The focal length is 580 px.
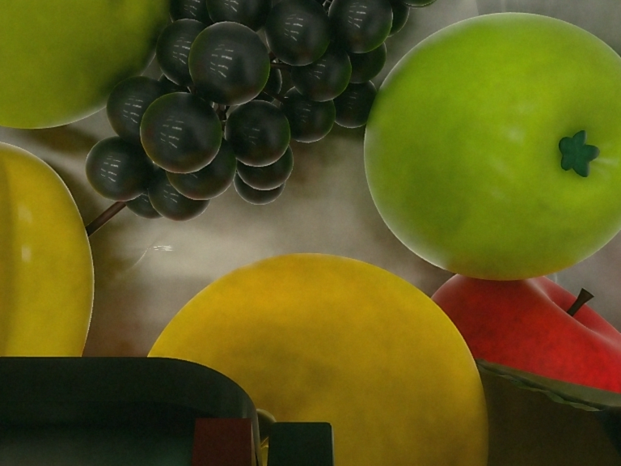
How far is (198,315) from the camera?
0.114 m

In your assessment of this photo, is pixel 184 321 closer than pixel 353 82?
Yes

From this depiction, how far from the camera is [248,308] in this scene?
109 mm

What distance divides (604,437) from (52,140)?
16.9 cm

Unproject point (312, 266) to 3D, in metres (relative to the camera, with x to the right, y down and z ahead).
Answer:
(0.000, 0.007, 0.117)

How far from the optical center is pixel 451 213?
5.75 inches

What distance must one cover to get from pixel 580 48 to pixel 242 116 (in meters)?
0.083

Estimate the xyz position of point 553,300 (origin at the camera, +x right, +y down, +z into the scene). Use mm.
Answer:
(80, 22, 191)

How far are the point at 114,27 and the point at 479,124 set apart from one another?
0.279 ft

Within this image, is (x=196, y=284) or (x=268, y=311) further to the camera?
(x=196, y=284)

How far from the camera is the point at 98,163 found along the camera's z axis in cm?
13.9

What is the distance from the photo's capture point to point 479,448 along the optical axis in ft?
0.361

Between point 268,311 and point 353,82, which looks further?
point 353,82

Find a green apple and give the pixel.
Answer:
(515,170)

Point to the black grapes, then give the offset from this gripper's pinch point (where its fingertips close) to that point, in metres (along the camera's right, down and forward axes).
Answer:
(200,48), offset (-0.021, -0.064, -0.033)

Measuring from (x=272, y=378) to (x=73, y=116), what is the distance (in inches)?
3.23

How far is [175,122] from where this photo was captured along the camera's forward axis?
112mm

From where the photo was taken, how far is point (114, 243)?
0.194 metres

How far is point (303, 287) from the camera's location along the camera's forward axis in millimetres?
110
